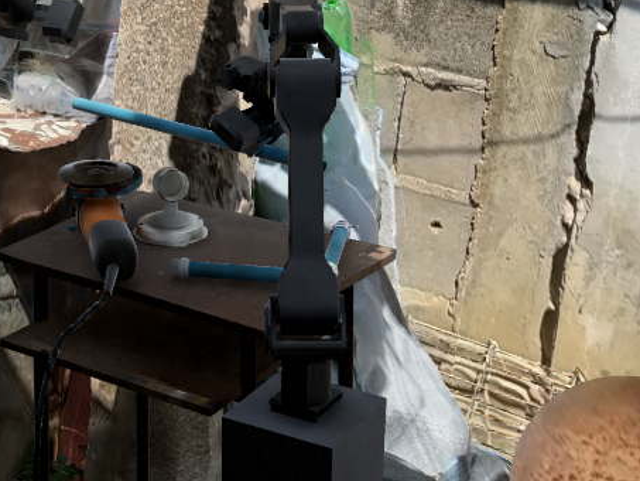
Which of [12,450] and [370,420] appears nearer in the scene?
[370,420]

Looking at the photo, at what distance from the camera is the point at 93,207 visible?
2097mm

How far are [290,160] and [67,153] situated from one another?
98.8cm

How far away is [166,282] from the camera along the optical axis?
200.9 cm

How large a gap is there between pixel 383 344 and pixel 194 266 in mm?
627

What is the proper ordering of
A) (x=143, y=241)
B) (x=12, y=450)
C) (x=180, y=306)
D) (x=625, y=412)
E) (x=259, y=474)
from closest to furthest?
(x=259, y=474) < (x=180, y=306) < (x=143, y=241) < (x=625, y=412) < (x=12, y=450)

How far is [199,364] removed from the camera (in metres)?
2.02

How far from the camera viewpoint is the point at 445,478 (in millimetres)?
2545

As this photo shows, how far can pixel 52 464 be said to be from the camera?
9.328ft

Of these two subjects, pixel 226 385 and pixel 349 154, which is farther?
pixel 349 154

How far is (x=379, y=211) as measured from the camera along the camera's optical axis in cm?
266.8

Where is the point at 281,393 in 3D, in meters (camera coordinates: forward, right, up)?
(1.655, -0.043, -0.173)

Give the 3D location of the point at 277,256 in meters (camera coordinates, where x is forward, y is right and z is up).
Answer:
(2.109, -0.061, -0.023)

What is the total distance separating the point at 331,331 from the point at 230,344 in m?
0.46

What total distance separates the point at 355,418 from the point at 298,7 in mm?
518

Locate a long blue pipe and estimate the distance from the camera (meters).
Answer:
(185,130), 2.174 meters

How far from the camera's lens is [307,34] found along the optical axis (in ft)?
5.68

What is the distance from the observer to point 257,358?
80.37 inches
